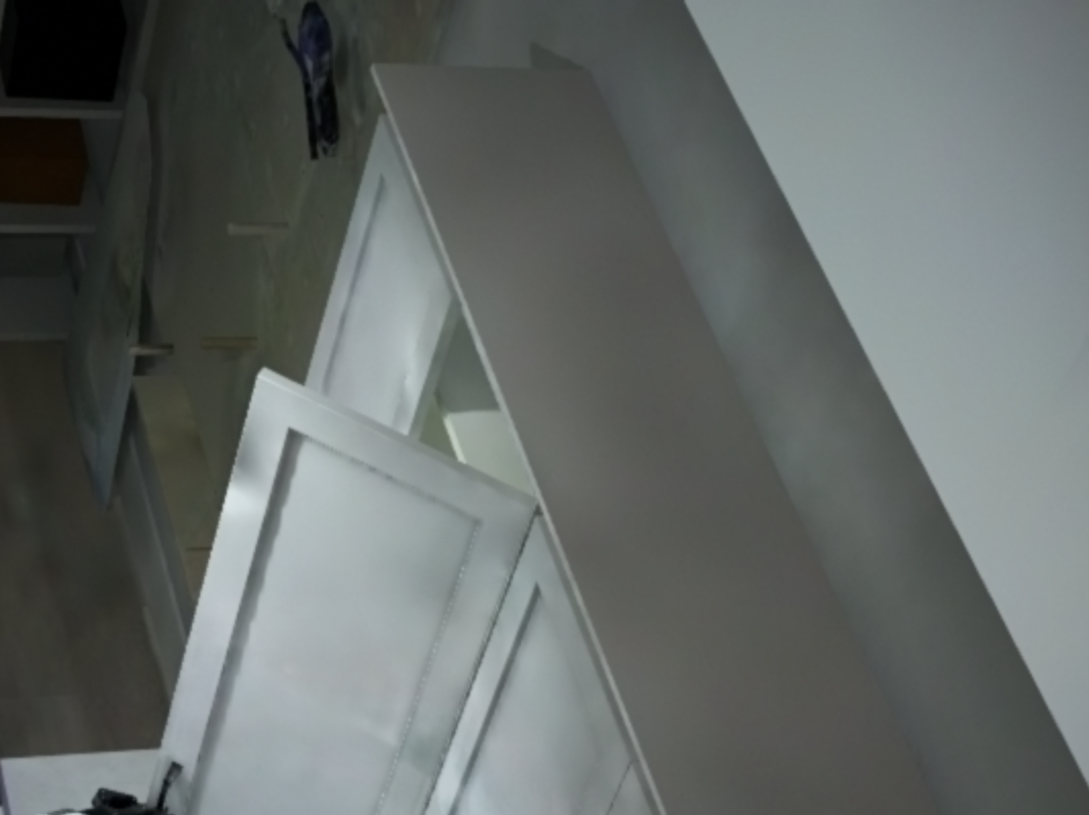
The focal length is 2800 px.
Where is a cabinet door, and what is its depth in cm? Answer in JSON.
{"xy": [338, 715], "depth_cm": 379.7}
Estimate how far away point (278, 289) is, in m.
5.40
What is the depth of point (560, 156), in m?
3.88
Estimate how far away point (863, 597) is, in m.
3.33
